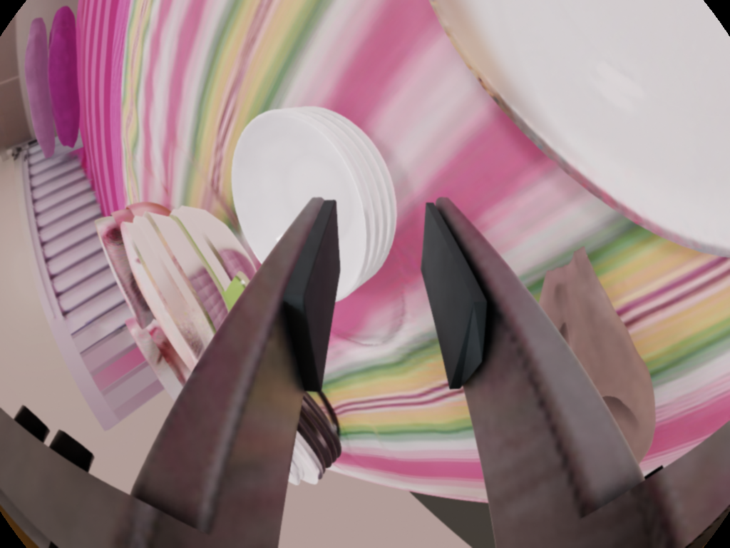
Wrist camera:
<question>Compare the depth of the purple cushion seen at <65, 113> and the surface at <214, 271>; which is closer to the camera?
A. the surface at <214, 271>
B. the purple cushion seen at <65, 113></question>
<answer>A</answer>
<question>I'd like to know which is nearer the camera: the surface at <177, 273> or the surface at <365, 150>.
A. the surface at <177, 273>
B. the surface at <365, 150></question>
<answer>B</answer>
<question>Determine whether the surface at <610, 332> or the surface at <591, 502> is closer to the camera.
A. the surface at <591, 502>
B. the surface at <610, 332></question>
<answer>A</answer>
